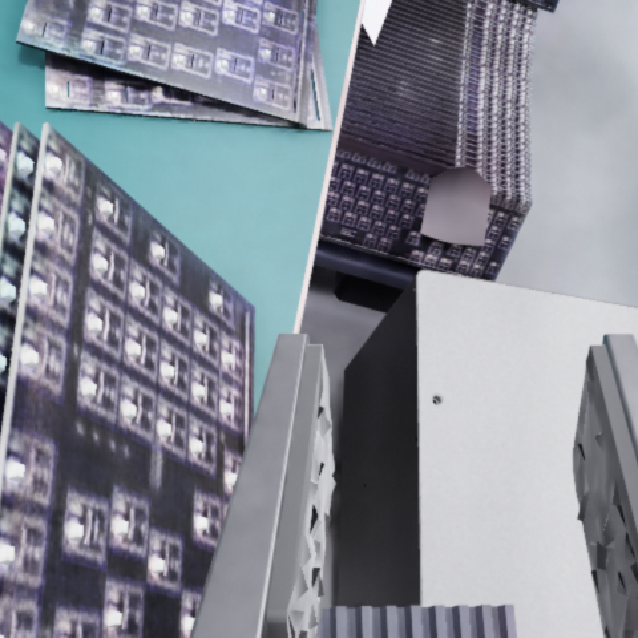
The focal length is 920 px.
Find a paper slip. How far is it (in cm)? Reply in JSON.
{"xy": [467, 205], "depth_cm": 108.9}
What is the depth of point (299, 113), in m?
0.426
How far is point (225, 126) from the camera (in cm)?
41.7
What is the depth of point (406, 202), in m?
1.098
